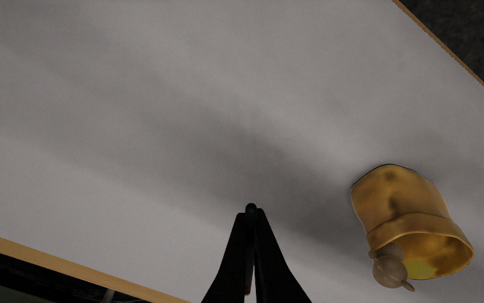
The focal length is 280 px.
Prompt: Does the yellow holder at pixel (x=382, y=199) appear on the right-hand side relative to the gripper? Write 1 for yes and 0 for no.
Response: 1

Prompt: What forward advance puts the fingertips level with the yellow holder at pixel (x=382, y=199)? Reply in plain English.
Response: Along where the gripper points, the separation between its tips and the yellow holder at pixel (x=382, y=199) is 0.089 m.

